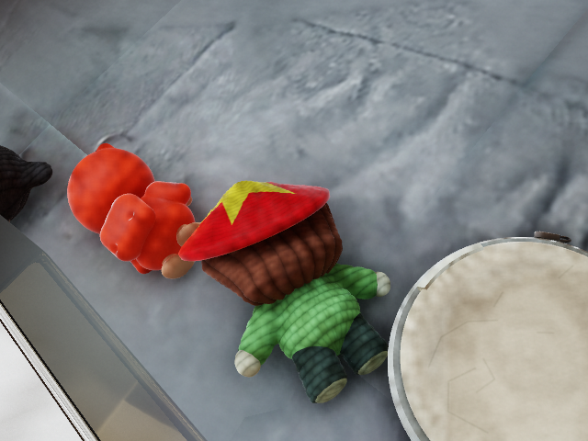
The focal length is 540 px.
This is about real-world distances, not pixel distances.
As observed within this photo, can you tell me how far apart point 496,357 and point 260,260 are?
0.322 ft

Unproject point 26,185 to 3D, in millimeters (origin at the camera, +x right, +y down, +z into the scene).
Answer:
(-159, -21, 328)

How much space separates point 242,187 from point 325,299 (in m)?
0.064

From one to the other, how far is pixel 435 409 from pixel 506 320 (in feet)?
0.136

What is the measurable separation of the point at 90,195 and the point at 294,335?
13.7 cm

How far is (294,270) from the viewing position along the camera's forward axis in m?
0.227

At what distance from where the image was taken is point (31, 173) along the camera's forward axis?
32.9 centimetres

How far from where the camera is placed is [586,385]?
0.587 feet

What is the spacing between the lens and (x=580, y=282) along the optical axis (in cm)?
19.4

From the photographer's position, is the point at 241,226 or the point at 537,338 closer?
the point at 537,338

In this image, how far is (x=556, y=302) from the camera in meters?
0.193

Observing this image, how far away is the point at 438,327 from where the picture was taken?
0.664ft

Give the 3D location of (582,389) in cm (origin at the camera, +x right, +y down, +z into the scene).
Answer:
(9.7, 5.6, 17.9)

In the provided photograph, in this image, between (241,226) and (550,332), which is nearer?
(550,332)

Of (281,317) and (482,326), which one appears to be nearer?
(482,326)

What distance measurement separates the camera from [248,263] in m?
0.226

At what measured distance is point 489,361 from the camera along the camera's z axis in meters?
0.191

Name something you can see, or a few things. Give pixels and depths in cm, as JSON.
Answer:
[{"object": "crochet doll", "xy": [233, 244], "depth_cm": 22.3}, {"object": "red figure keychain", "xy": [156, 236], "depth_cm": 27.3}]
